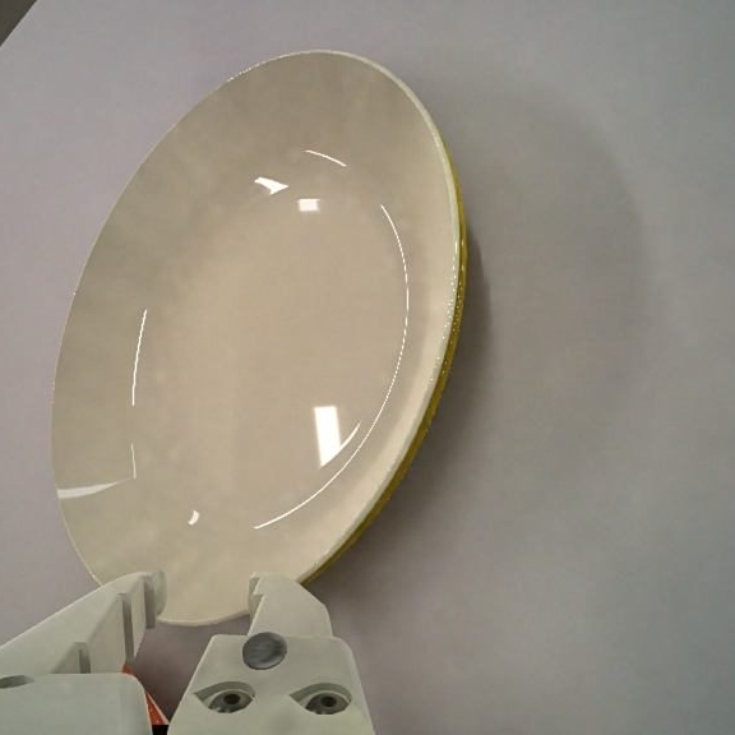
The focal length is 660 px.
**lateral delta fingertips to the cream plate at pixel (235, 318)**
Left 0.013 meters

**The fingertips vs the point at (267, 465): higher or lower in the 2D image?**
Lower

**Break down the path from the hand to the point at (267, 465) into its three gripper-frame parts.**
Right 0.002 meters, up 0.003 meters, forward 0.087 meters

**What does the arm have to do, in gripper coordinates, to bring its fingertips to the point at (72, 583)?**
Left 0.094 meters, down 0.074 meters, forward 0.154 meters

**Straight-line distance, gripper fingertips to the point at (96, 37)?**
0.424 meters

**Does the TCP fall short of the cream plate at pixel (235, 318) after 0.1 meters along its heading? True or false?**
True

